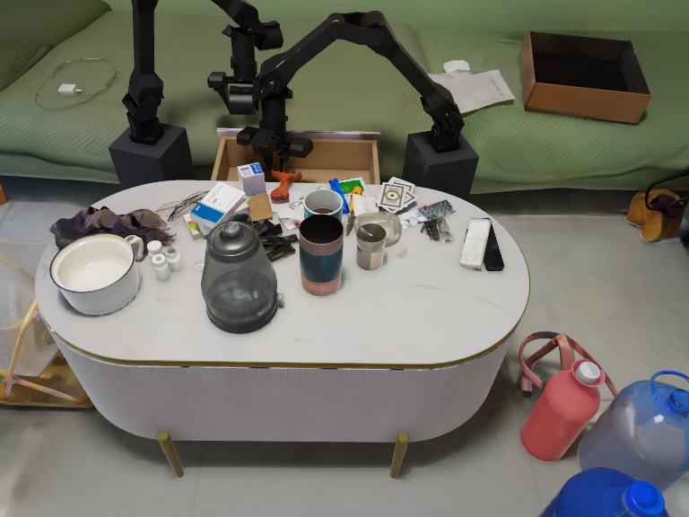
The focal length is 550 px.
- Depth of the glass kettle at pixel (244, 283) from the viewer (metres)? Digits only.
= 0.921
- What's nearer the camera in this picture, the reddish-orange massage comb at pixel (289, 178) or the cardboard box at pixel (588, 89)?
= reddish-orange massage comb
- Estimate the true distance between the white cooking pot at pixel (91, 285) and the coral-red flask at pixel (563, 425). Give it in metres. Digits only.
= 1.027
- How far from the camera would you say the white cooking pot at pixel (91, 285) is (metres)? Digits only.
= 1.034
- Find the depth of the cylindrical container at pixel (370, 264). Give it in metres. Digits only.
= 1.104
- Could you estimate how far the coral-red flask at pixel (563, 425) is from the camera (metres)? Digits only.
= 1.214
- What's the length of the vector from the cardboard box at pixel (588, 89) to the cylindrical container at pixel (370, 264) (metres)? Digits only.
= 0.964
